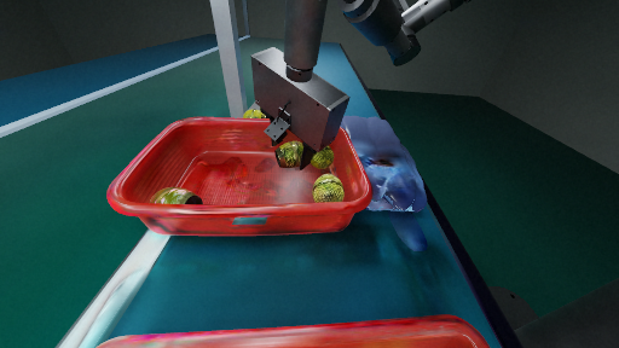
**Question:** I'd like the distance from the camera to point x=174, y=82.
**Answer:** 88.0 cm

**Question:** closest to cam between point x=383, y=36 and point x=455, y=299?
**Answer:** point x=455, y=299

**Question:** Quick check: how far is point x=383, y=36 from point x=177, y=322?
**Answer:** 48.4 cm

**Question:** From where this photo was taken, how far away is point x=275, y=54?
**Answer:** 30.9 cm

